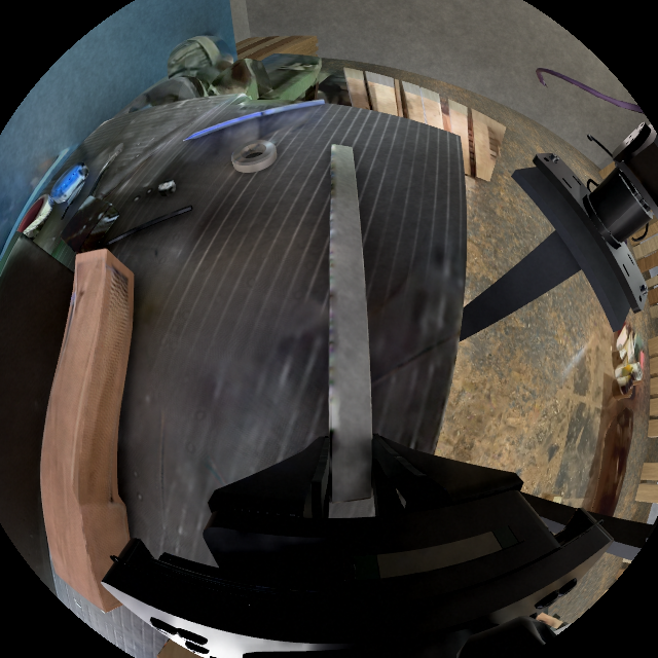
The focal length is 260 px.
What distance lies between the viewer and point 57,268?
127mm

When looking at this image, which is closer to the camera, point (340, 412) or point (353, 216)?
point (340, 412)

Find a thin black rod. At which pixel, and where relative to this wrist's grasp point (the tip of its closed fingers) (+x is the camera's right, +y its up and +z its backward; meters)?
(154, 222), offset (-0.166, 0.152, -0.066)

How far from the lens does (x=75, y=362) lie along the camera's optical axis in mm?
117

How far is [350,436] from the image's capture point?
0.370 ft

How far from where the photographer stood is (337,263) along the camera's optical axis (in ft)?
0.480

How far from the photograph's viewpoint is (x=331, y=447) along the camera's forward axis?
0.359 ft

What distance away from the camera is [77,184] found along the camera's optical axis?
0.212m

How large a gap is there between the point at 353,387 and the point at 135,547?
10.7cm

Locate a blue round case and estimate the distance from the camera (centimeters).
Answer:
(68, 186), 20.5 centimeters

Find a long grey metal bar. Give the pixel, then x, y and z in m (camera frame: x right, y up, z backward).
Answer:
(344, 225), at (0.010, 0.066, -0.160)

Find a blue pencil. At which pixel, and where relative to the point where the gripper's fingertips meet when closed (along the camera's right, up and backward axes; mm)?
[221,125], offset (-139, 300, -111)

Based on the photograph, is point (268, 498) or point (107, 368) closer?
point (268, 498)

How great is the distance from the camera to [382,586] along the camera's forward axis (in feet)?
0.084

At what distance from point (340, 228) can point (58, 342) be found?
0.841ft

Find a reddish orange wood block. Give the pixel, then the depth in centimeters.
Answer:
[78, 468], 9.0 centimeters

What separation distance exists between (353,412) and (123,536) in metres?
0.196

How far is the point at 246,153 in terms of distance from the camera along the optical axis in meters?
0.212

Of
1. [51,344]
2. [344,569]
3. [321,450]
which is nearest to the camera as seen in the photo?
[344,569]

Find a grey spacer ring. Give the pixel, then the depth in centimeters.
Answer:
(259, 147), 21.1 centimeters

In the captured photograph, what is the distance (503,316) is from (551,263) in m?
0.141

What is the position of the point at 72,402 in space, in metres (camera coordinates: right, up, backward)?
(-0.164, -0.047, -0.106)

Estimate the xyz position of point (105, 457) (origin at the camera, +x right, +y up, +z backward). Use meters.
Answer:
(-0.148, -0.084, -0.115)
